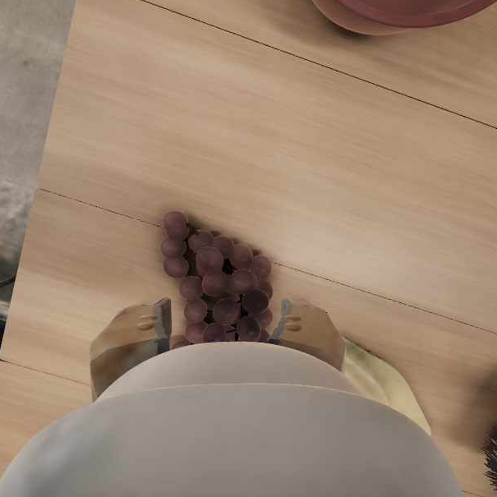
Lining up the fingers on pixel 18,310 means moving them 16.8 cm left and 1.9 cm down.
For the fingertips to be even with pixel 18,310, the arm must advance 4.0 cm.
